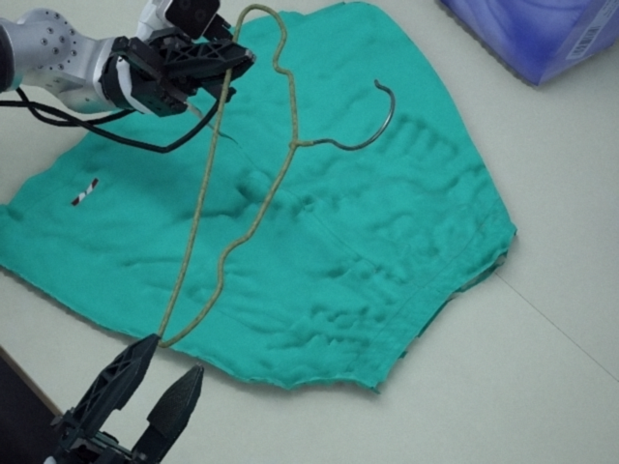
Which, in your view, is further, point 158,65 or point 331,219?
point 331,219

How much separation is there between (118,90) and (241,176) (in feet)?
0.64

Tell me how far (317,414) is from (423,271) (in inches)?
7.17

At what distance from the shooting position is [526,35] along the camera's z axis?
1.35 metres

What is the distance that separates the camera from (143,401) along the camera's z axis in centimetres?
109.0

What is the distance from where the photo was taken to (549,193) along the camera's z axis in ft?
4.28

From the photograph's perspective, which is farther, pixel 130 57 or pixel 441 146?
pixel 441 146

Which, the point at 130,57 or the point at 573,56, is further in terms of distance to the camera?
the point at 573,56

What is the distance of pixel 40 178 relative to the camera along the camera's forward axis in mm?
1194

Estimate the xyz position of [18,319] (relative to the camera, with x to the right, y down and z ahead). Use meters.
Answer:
(-0.241, 0.072, 1.117)

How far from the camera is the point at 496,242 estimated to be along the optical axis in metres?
1.23

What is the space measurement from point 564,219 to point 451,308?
6.55 inches

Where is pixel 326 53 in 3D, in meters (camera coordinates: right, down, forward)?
(0.017, -0.179, 1.356)

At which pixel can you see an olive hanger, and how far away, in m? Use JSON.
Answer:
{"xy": [254, 225], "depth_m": 0.924}

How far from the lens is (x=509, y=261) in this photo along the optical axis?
1245 millimetres

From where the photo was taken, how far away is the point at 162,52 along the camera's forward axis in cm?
107.1

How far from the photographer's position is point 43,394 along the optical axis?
1083 millimetres

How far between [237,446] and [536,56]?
1.719 ft
